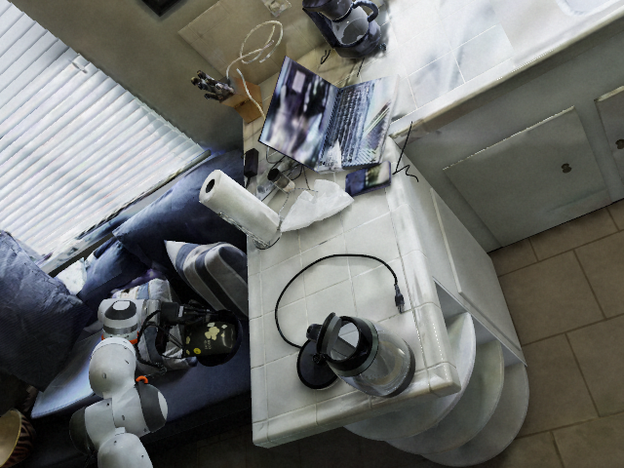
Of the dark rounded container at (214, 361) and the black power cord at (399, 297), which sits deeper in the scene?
The dark rounded container.
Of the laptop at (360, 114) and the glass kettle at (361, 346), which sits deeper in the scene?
The laptop.
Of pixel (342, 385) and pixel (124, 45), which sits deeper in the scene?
Pixel (124, 45).
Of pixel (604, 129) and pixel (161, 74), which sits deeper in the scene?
Pixel (161, 74).
